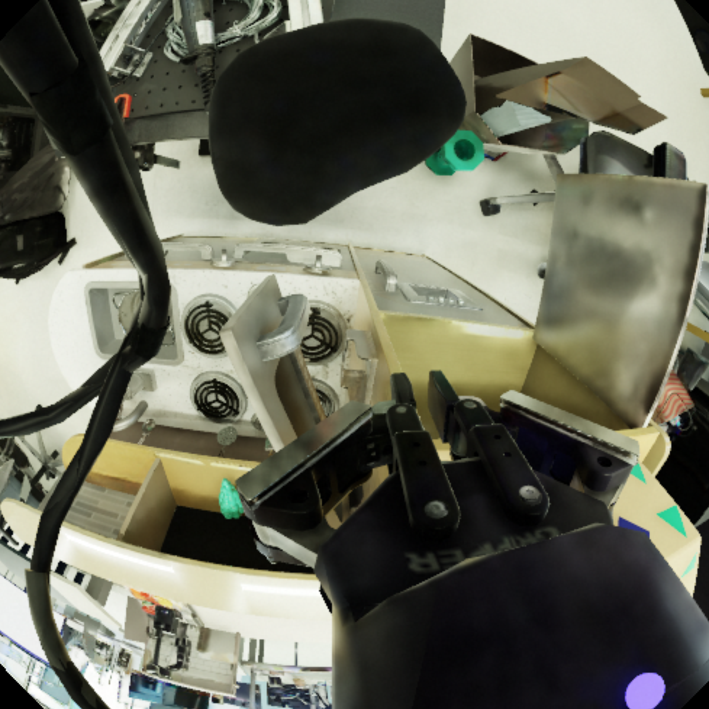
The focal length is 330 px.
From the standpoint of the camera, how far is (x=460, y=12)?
693 mm

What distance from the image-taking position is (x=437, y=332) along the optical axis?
44.1 cm

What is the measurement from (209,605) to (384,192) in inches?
46.39

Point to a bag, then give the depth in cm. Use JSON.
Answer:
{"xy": [47, 187], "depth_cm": 71.8}

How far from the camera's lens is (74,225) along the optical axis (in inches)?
37.30

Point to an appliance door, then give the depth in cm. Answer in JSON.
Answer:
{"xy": [618, 222], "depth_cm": 25.2}

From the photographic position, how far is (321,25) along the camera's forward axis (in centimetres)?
1.5

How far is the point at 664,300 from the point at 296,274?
549 millimetres

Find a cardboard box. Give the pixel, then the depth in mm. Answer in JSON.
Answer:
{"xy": [611, 108], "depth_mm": 440}

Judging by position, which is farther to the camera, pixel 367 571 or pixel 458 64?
pixel 458 64

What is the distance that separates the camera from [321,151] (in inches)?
0.71

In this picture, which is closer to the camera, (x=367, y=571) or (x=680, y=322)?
(x=367, y=571)

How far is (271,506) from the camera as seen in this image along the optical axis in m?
0.078

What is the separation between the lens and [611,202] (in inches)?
10.08

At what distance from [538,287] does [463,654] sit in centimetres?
142.8

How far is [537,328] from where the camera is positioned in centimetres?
43.6

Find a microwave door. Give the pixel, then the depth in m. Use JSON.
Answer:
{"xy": [287, 411], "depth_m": 0.288}

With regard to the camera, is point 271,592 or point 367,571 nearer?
point 367,571

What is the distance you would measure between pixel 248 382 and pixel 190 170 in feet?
3.638

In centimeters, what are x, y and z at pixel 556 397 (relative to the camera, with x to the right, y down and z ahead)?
(28.6, 6.2, 40.4)

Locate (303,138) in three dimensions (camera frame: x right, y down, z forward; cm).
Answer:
(-0.3, -1.3, 1.7)
